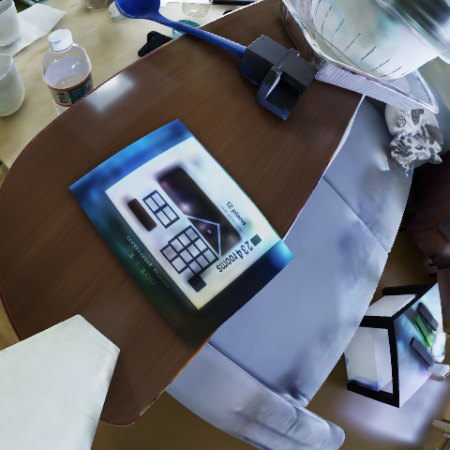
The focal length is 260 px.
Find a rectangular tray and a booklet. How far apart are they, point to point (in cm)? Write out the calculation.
Rectangular tray: at (292, 19), depth: about 30.6 cm
Booklet: at (164, 181), depth: about 23.9 cm
Offset in the image plane: about 33.5 cm
Depth offset = 30.6 - 23.9 = 6.7 cm
Total distance = sqrt(offset in the image plane^2 + depth offset^2) = sqrt(33.5^2 + 6.7^2) = 34.2 cm
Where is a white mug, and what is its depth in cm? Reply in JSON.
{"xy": [3, 97], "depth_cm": 32.8}
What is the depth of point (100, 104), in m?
0.249
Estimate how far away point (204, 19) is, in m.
0.532
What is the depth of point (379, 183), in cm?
113.6
